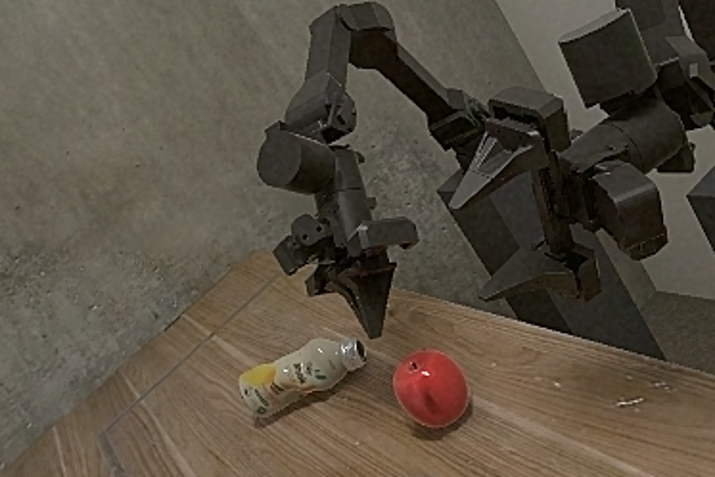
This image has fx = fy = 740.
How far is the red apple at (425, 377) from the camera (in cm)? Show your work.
Physical span ≈ 7.8 cm
Edge pixels: (414, 353), (448, 423)
Span in pixels = √((448 - 414)² + (423 - 353)²) = 78 px
Distance from the camera = focal length × physical span / span in pixels = 740 × 7.8 / 78 = 74.0 cm
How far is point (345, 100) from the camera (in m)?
0.796
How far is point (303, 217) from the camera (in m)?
0.736
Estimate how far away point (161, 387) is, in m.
1.319
